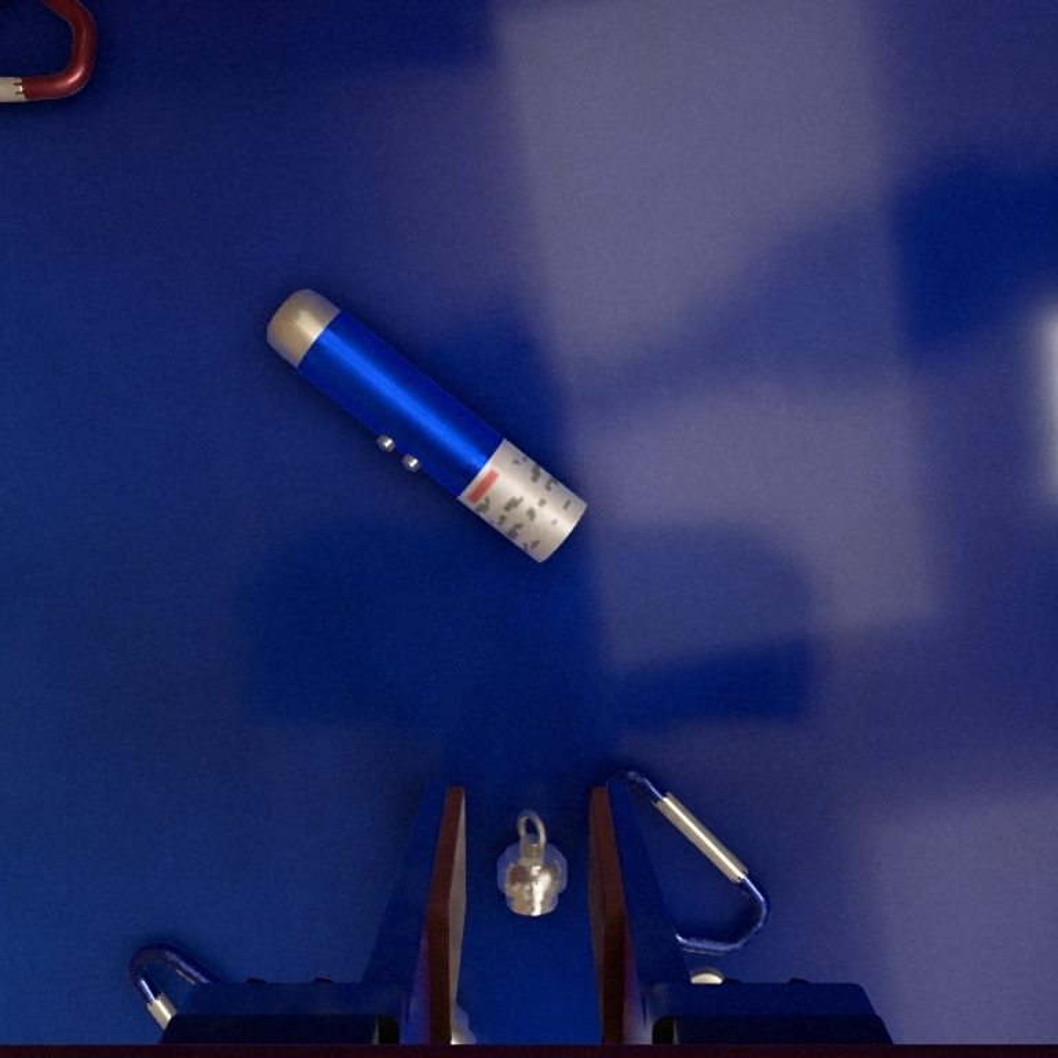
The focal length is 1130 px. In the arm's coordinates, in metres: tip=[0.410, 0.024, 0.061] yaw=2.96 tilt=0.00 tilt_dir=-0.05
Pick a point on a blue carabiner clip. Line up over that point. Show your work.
Blue carabiner clip: at (637, 776)
Going straight down, the gripper lands at: (527, 810)
Offset right in the picture ≈ 0.021 m
Offset up in the picture ≈ 0.009 m
Picture right, in the arm's axes = (cos(yaw), sin(yaw)) = (cos(2.96), sin(2.96)) = (-0.984, 0.181)
Picture up, in the arm's axes = (-sin(yaw), cos(yaw)) = (-0.181, -0.984)
Move = offset right × picture right + offset up × picture up = 0.021 × (-0.984, 0.181) + 0.009 × (-0.181, -0.984) = (-0.022, -0.005) m
Goal = tip + move = (0.410, 0.024) + (-0.022, -0.005) = (0.388, 0.019) m
Distance to move = √((-0.022)² + (-0.005)²) = 0.023 m
Lined up already (within 0.02 m)? 0.023 ≥ 0.02, so no
